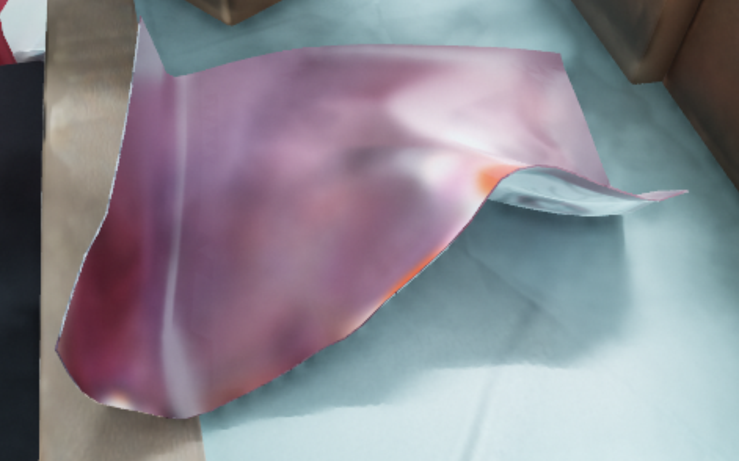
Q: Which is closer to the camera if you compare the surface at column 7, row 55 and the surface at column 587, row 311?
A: the surface at column 587, row 311
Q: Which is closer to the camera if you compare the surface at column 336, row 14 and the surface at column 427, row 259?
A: the surface at column 427, row 259
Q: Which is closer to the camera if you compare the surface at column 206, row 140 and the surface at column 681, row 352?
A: the surface at column 681, row 352
